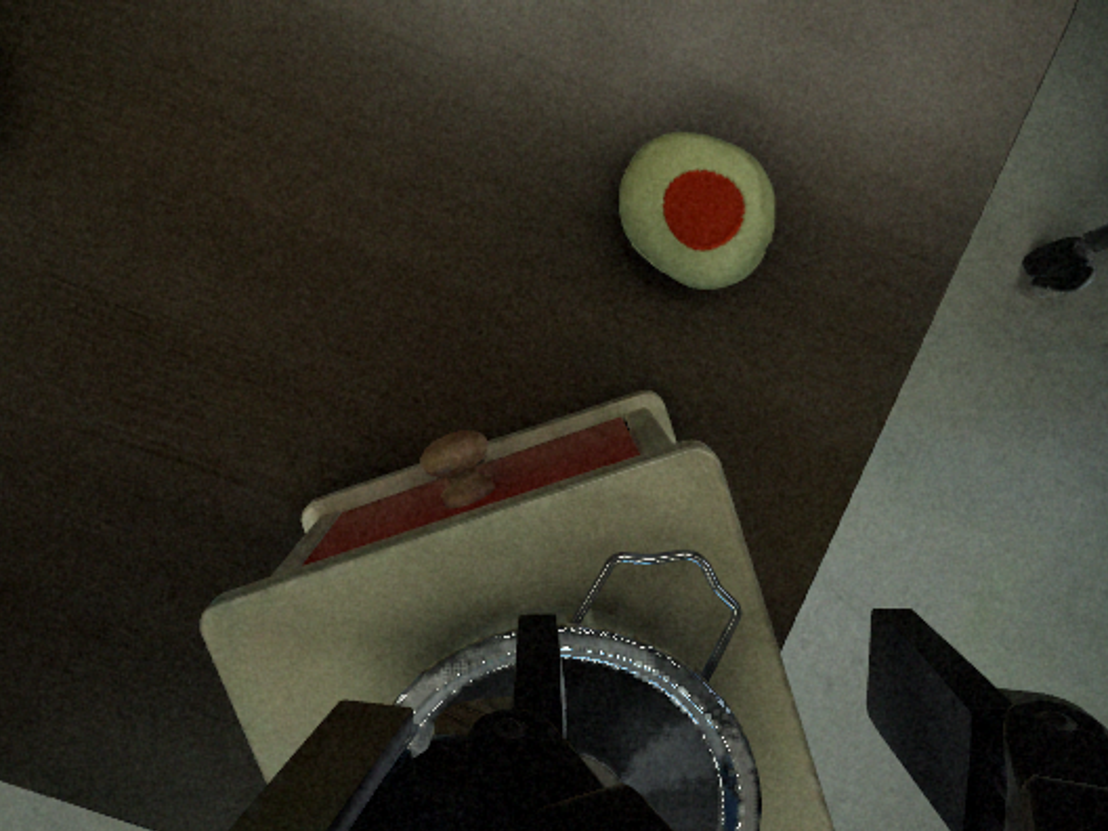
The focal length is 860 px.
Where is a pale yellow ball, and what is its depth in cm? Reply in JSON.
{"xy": [697, 187], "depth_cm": 28.3}
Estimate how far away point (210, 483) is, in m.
0.341
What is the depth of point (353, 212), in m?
0.320
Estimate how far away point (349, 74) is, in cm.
31.1
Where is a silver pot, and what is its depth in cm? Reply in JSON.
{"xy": [494, 626], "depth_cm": 22.2}
